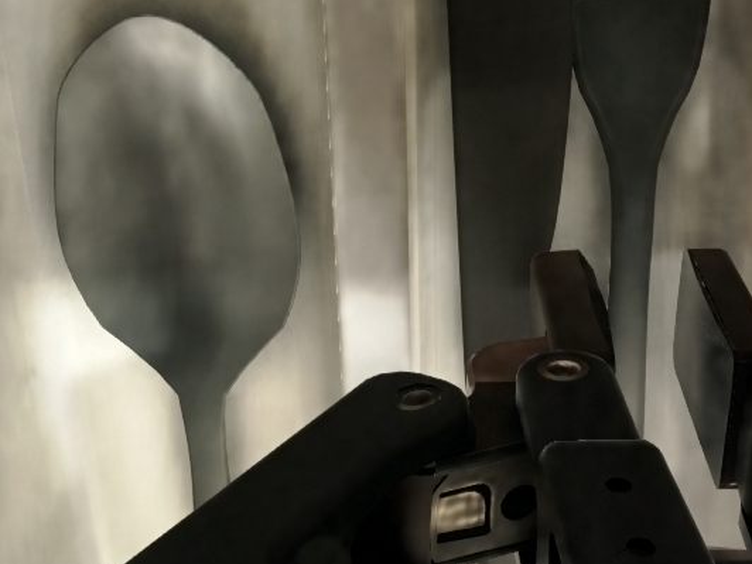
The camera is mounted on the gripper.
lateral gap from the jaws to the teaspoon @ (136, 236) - 7.9cm left
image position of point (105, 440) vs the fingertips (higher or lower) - lower
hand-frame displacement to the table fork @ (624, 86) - 0.0cm right, 3.4cm up, 0.9cm forward
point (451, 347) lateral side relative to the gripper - left
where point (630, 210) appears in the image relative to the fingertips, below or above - above
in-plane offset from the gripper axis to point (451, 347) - 2.7cm left, 1.2cm down
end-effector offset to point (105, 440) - 9.0cm left, 3.1cm down, 1.0cm forward
